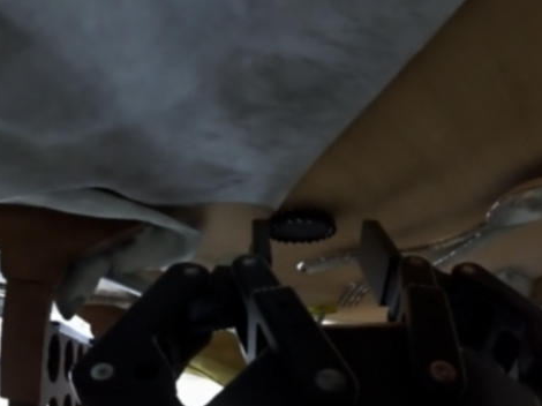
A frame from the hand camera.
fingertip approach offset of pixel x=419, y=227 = 2 centimeters.
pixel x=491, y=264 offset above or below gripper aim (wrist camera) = Down: 7 centimeters.
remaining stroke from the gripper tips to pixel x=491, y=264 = 8 centimeters.
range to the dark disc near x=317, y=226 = 18 centimeters.
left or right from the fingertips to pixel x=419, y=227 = Right.
